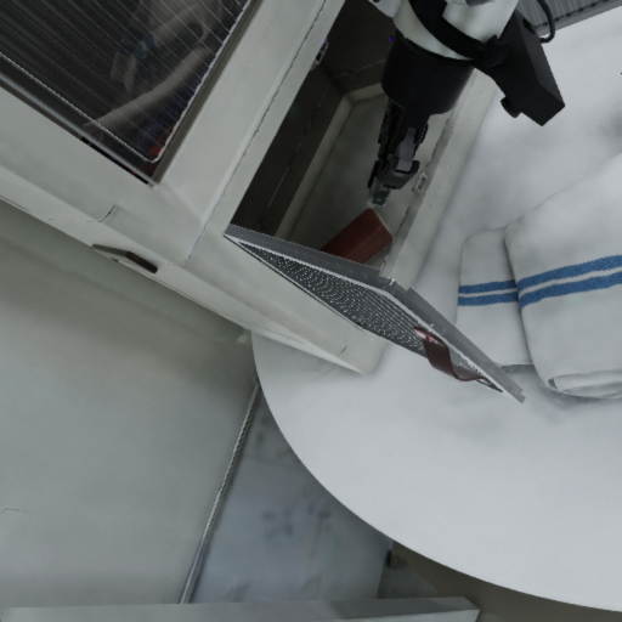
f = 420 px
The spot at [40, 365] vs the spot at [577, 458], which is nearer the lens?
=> the spot at [577, 458]
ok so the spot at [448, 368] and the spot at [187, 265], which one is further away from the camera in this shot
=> the spot at [187, 265]
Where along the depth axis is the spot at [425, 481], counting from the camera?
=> 40.6 centimetres
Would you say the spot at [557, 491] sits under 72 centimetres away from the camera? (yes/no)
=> yes
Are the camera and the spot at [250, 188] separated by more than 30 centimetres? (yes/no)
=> yes
